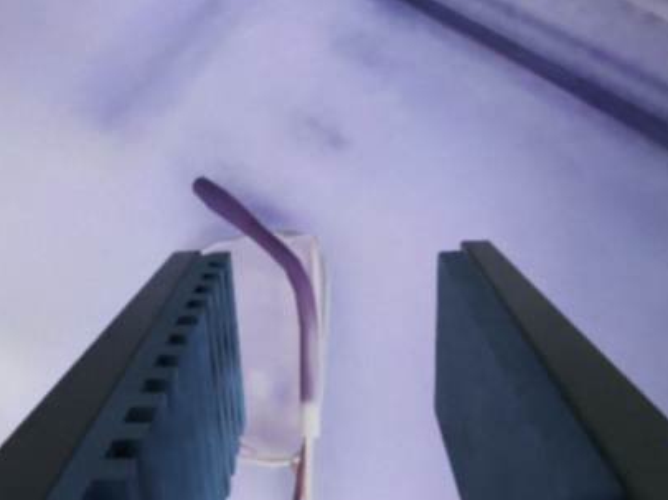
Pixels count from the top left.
[INFO] lateral and vertical end effector move to the point at (437, 48): 2.9 centimeters right and 3.4 centimeters up
[INFO] Euclidean distance to the point at (525, 28) from fingertips: 12.6 centimeters
[INFO] the point at (437, 48) offset from fingertips along pointing direction: 11.3 centimeters
